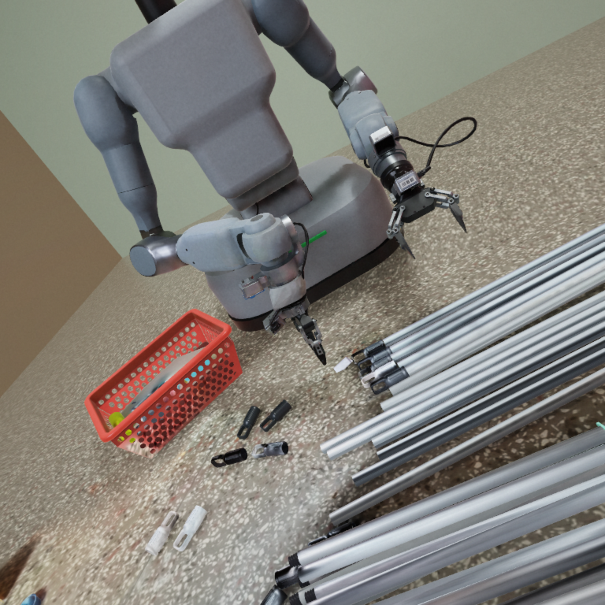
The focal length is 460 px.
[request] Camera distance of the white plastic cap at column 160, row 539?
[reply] 92.1 cm
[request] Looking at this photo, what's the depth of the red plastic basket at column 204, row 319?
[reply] 132.6 cm
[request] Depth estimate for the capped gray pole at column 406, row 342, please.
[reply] 101.2 cm
